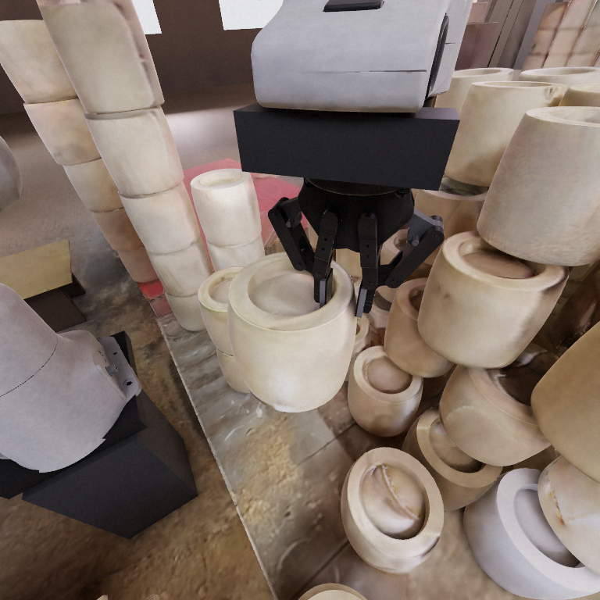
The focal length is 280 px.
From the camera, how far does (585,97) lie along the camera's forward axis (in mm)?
334

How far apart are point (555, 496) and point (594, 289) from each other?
25.2 cm

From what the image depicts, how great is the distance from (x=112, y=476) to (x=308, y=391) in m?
0.366

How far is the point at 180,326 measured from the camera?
0.832m

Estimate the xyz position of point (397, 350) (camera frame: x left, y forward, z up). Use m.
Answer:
(-0.173, 0.506, -0.090)

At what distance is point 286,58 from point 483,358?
0.376 metres

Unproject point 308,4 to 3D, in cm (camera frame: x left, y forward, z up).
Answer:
(-0.3, 11.2, 11.7)

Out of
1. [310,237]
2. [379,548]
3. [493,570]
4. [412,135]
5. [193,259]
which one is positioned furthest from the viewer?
[310,237]

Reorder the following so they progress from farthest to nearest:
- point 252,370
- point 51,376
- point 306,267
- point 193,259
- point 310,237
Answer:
point 310,237, point 193,259, point 51,376, point 252,370, point 306,267

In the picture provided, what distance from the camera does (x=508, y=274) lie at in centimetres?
33.6

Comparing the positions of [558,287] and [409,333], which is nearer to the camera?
[558,287]

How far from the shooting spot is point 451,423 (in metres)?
0.416

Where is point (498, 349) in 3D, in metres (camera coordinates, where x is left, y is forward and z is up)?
(-0.233, 0.334, -0.058)

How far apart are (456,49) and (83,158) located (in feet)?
2.957

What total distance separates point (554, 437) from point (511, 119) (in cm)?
42.2

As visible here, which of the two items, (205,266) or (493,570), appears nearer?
(493,570)

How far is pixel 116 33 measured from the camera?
1.343 ft

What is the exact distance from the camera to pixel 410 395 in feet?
1.606

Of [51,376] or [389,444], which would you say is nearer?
[51,376]

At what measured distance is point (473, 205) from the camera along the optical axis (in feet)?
1.475

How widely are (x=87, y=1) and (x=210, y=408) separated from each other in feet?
2.295

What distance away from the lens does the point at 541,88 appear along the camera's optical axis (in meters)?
0.386

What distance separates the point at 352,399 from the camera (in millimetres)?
550
